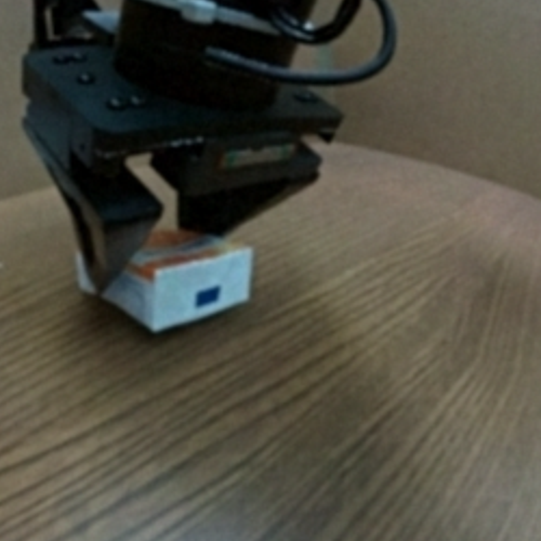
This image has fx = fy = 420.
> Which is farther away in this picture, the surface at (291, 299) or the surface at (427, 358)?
The surface at (291, 299).
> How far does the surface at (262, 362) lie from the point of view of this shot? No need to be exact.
Approx. 16 centimetres.
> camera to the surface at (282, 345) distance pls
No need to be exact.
Approx. 17 centimetres.
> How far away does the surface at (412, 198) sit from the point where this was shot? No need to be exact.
Approx. 47 centimetres.
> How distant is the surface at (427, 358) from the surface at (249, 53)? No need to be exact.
Approx. 14 centimetres.
